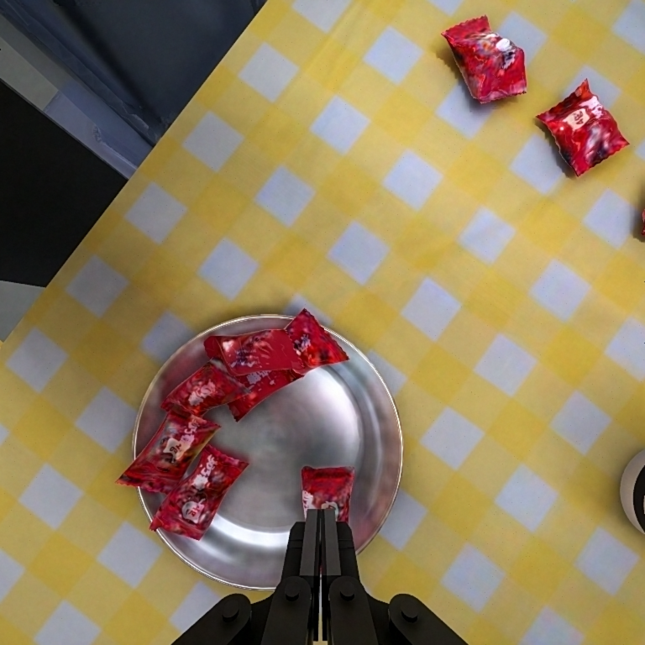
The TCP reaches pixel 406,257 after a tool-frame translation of 5.1 cm right, 14.0 cm up and 2.7 cm forward.
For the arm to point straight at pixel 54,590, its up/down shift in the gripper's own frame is 4.9 cm down.
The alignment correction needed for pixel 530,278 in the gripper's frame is 12.3 cm right and 12.8 cm up.
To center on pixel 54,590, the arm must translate left.
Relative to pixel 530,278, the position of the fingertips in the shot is lower.
